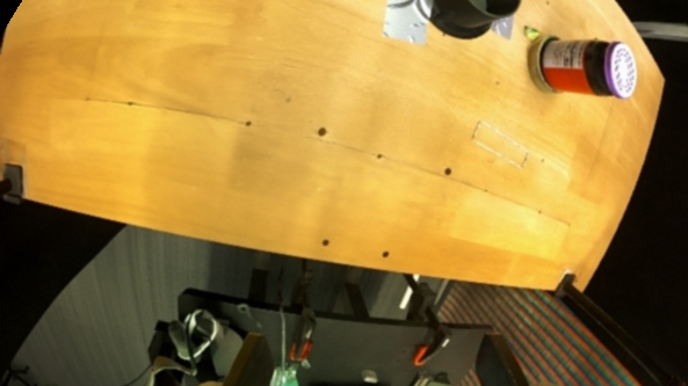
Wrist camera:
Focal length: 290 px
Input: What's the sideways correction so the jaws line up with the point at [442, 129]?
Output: Right 82 millimeters.
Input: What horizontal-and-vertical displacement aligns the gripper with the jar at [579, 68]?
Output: Right 230 millimeters, up 168 millimeters.
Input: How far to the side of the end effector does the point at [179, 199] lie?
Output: Left 219 millimeters.
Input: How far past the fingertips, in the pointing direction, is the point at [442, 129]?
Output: 246 millimeters.
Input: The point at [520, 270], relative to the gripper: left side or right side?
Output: Right.
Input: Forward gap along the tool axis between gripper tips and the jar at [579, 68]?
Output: 185 millimeters.
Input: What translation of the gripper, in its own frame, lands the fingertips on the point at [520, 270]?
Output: Right 262 millimeters, down 153 millimeters, forward 311 millimeters.
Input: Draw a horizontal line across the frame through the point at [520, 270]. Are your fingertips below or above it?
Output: Below.
